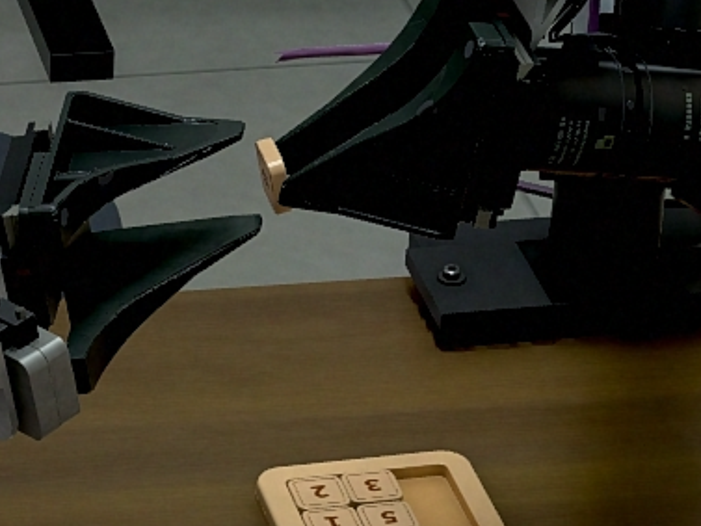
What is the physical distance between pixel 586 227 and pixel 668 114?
0.351 m

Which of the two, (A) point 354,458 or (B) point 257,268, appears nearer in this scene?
(A) point 354,458

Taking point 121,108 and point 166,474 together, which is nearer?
point 121,108

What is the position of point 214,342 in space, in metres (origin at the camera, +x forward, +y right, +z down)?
(1.968, -0.074, 0.044)

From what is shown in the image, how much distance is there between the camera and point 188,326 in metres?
1.982

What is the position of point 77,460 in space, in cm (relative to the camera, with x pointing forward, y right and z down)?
(185.8, -14.1, 10.2)

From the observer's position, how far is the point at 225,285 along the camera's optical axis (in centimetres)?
350.5

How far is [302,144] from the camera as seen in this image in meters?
1.627

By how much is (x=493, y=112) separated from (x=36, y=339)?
0.230 metres

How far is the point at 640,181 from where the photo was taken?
196.4 cm

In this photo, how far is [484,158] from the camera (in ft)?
5.301

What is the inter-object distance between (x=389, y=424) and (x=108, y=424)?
14.9 centimetres

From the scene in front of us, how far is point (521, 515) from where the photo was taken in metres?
1.835

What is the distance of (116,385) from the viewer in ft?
6.310

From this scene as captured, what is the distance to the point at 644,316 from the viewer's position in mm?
2001

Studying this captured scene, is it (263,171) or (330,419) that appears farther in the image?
(330,419)

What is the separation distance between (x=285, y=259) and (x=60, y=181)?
200.1 cm
